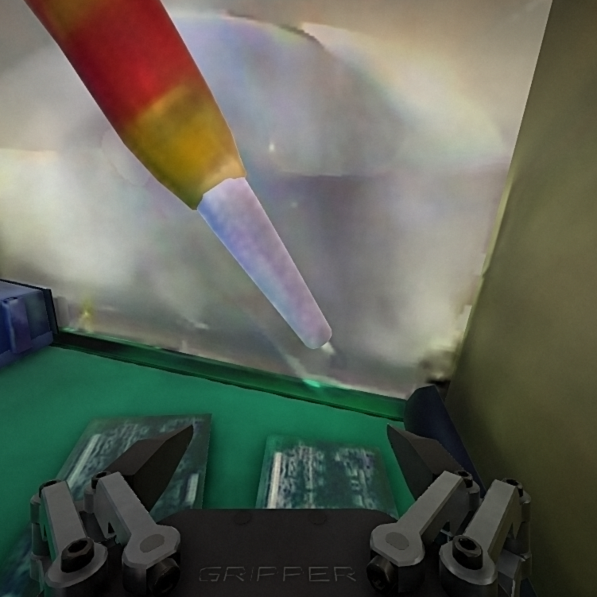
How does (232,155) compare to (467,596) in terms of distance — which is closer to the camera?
(467,596)

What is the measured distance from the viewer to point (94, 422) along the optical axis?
0.25 metres

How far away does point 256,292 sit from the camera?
1.123 ft

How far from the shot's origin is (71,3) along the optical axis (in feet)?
0.48

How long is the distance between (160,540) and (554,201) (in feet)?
0.93

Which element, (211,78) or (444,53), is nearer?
(444,53)

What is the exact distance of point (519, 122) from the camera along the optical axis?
0.901 ft

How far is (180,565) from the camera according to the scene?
0.07 m

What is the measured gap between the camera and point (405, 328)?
32.9 cm

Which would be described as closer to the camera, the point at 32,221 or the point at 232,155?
the point at 232,155

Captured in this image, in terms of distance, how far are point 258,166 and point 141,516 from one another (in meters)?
0.31

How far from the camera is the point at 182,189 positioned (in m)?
0.20

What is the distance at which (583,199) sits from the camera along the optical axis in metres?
0.19

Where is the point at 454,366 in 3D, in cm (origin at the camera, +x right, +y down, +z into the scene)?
(17.1, 7.5, 33.0)

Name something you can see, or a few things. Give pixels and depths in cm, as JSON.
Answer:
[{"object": "tapered red-yellow cylinder", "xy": [192, 153], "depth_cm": 18.6}]

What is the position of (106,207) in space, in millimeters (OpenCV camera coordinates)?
(-219, -104, 344)

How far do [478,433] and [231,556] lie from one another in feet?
0.89
